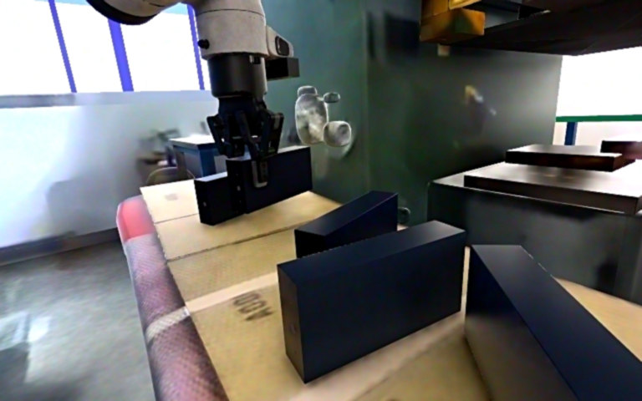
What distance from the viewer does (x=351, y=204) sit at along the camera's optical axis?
362 mm

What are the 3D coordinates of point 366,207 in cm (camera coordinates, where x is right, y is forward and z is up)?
(4.8, 34.7, -0.8)

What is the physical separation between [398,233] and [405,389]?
0.11 m

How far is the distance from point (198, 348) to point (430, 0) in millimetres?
542

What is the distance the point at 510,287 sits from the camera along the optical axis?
187 millimetres

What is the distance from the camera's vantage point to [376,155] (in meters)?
0.60

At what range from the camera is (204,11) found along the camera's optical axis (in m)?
0.39

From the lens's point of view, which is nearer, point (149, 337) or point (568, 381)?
point (568, 381)

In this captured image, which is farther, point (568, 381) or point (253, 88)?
point (253, 88)

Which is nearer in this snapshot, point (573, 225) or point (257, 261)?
point (257, 261)

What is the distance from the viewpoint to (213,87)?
16.68 inches

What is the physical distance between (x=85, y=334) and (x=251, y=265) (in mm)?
1501

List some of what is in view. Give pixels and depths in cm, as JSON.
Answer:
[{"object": "dark box", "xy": [292, 162], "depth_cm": 53.1}]

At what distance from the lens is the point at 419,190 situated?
685mm

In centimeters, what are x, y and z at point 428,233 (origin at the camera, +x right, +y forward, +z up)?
(8.8, 27.0, -2.7)

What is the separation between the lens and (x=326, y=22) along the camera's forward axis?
0.60 meters

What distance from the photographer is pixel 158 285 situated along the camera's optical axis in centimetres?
38.1

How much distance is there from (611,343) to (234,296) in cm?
29.4
